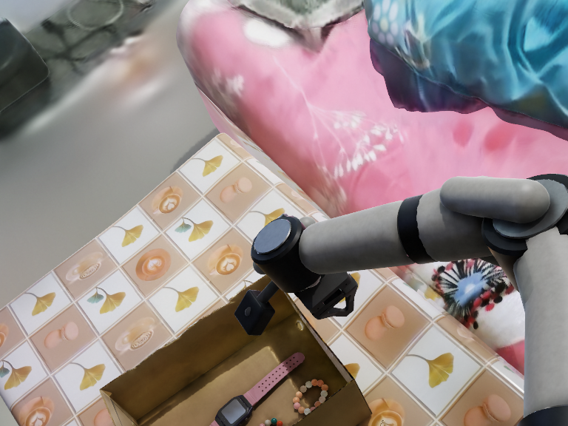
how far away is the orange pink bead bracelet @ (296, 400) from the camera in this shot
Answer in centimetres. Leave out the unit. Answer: 119
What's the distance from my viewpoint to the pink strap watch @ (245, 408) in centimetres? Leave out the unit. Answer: 120
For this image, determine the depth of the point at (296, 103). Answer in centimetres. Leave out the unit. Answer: 151
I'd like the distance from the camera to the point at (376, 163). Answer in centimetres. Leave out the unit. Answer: 137
